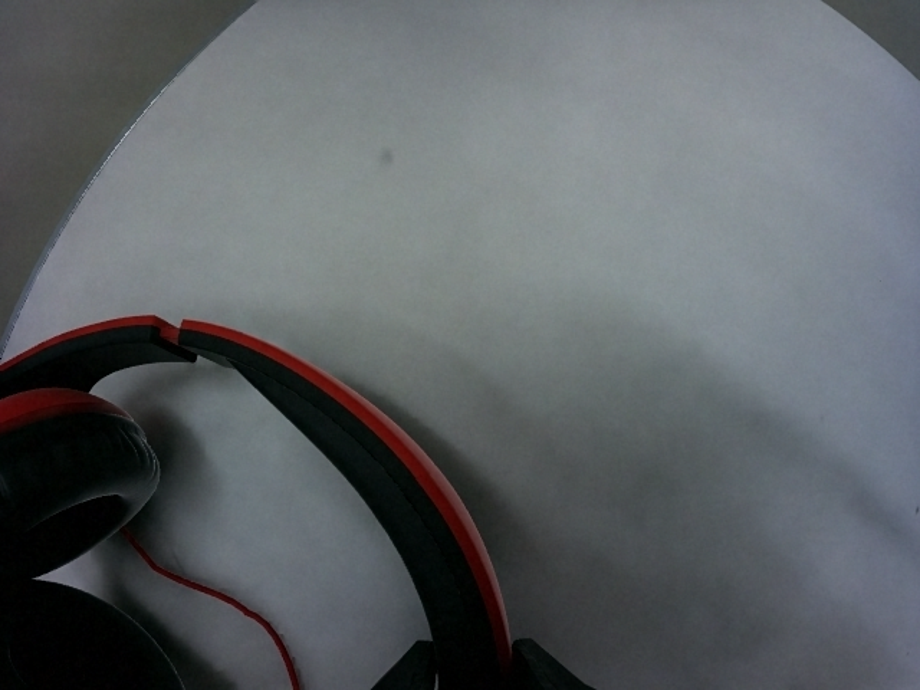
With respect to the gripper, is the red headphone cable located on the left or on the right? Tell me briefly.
left
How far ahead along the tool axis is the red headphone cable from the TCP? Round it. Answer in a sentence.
It's 2 centimeters.
